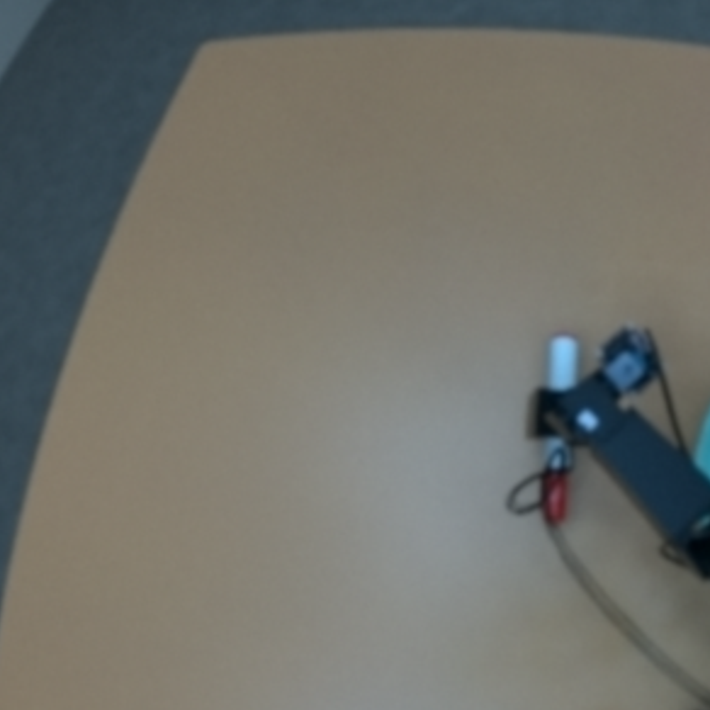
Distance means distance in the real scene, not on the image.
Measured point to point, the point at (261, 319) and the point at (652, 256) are 320 mm apart.
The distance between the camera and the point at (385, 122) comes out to 621 mm.
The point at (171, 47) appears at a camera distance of 1981 mm.
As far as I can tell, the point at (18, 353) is 1676 mm from the camera.
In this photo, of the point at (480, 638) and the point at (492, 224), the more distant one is the point at (492, 224).
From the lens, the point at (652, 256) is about 498 mm away.
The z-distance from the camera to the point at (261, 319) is 575 mm.
